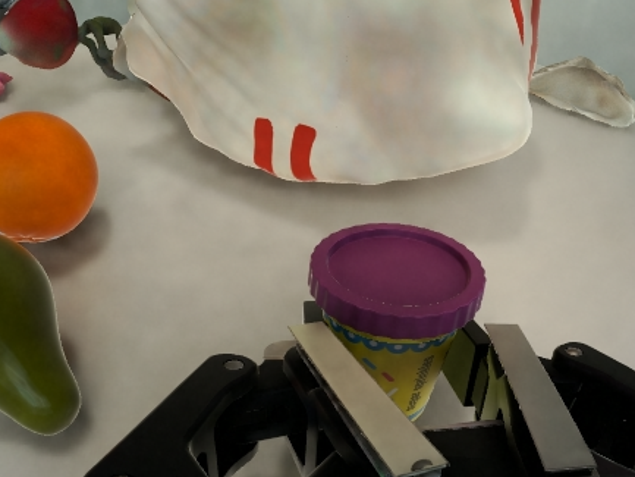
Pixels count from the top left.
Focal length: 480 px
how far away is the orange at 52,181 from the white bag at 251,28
122 mm

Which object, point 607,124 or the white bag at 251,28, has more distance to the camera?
point 607,124

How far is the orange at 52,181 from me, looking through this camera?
195 mm

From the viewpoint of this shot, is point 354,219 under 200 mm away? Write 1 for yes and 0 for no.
0

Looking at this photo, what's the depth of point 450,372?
149 mm

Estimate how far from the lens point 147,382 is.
171 mm

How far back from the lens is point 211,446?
95 mm

